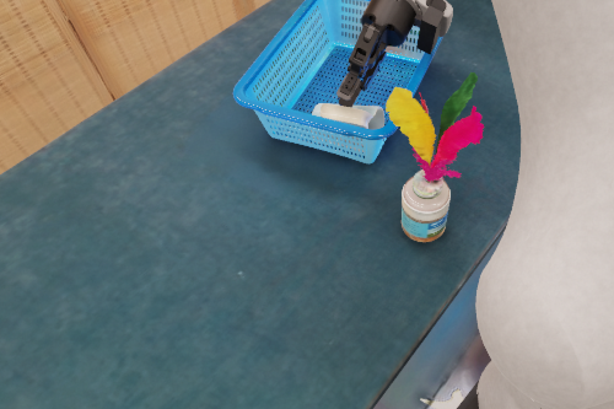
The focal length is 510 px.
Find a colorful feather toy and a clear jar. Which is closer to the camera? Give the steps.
Colorful feather toy: pixel (411, 116), depth ≈ 56.9 cm
Clear jar: pixel (409, 224), depth ≈ 71.9 cm
Comparison: 56.9 < 71.9
Closer to the camera: colorful feather toy
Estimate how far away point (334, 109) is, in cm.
75.8
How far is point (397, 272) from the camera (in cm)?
71.9
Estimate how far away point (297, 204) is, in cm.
79.2
